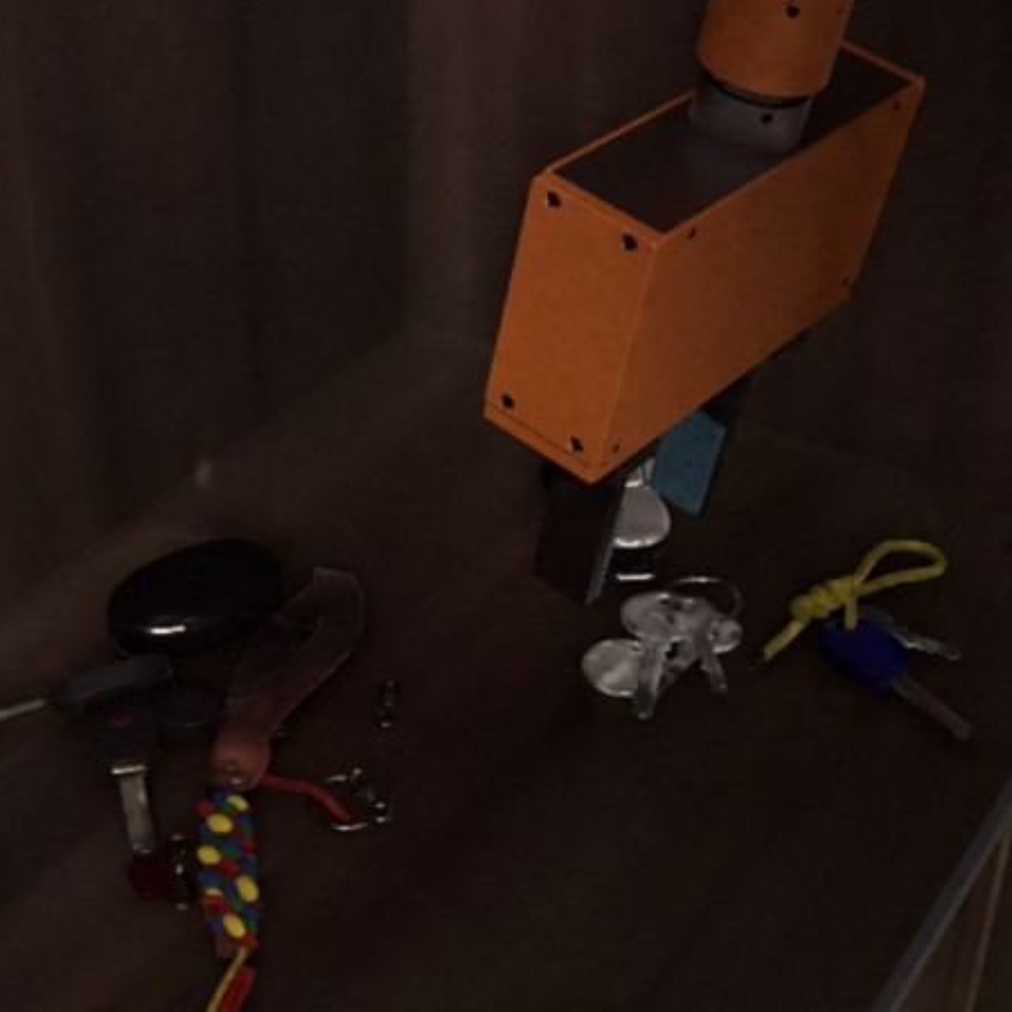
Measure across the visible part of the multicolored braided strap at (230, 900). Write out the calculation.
Real size: about 1.8 cm
Edges: (203, 902), (261, 898)
Size in the image = sqrt((261 - 203)^2 + (902 - 898)^2) = 58 px
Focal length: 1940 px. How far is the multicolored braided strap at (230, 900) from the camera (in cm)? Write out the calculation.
Depth = focal length * real size / size in the image = 1940 * 1.8 / 58 = 60.2 cm
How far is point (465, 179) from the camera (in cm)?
88.0
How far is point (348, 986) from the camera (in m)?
0.57
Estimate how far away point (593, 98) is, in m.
0.82
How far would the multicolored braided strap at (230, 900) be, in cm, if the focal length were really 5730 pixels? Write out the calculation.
Depth = focal length * real size / size in the image = 5730 * 1.8 / 58 = 177.8 cm
